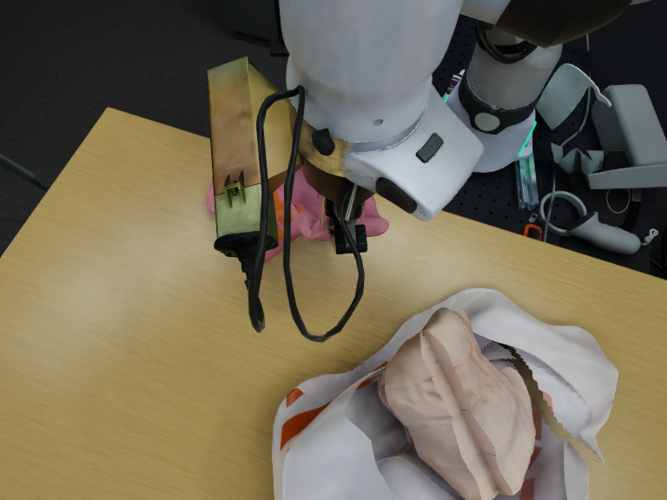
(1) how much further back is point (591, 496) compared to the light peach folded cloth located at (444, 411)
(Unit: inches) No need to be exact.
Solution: 3 in
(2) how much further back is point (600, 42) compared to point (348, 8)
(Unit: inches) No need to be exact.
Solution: 30 in
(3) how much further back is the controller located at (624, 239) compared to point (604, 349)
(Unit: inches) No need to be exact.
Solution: 7 in
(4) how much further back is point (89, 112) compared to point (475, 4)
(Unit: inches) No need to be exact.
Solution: 68 in
